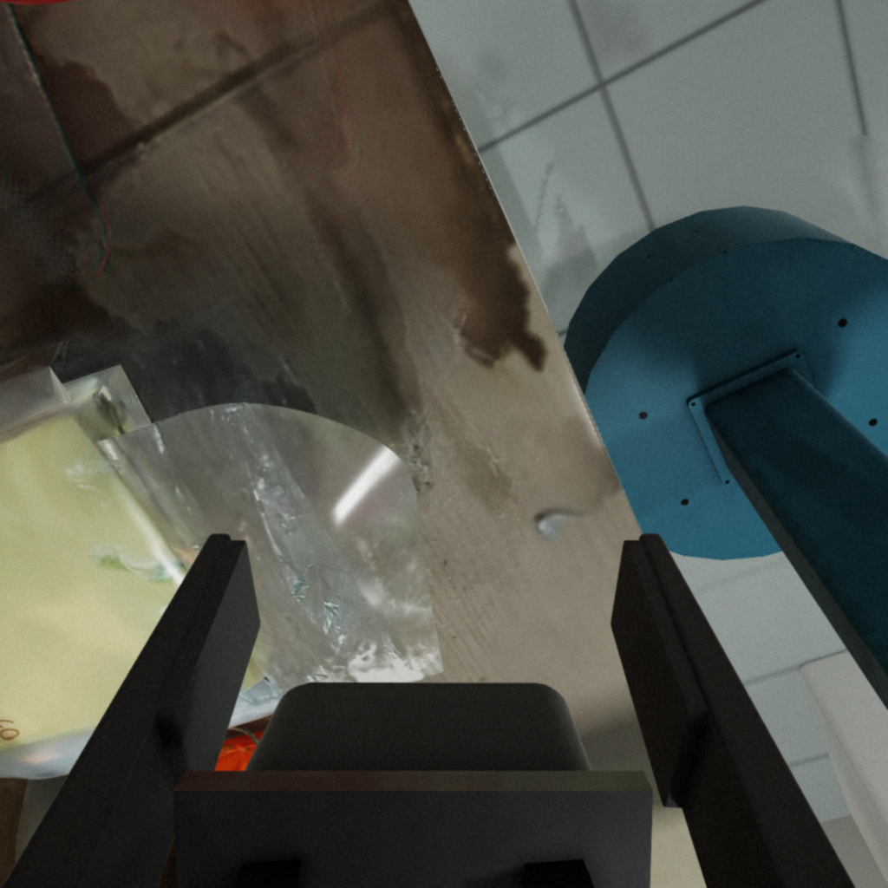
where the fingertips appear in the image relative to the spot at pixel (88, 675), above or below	above
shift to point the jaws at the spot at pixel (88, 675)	9.1 inches to the left; 10.3 inches down
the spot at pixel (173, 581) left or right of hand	left
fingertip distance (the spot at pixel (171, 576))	12.8 inches
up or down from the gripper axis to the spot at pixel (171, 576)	down
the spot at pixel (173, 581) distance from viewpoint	16.5 inches
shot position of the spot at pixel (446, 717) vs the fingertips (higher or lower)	lower
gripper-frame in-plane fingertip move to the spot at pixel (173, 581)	6.3 inches to the left; 7.3 inches down
